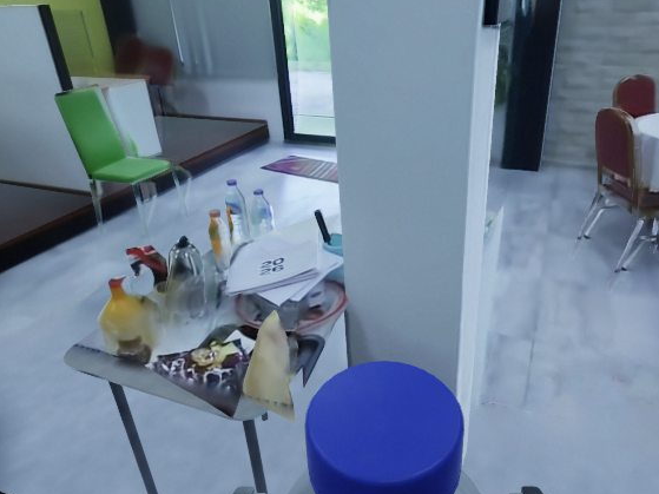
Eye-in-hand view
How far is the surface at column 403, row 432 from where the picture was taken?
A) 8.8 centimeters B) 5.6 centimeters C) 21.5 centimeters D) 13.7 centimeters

A) 8.8 centimeters

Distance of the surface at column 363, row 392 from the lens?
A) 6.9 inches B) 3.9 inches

B) 3.9 inches

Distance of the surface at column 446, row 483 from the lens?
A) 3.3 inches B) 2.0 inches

A) 3.3 inches

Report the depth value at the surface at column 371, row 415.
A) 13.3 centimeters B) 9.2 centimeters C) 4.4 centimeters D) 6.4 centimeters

B) 9.2 centimeters

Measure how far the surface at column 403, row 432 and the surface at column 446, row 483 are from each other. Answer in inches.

0.4 inches

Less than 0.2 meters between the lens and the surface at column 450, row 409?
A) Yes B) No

A) Yes

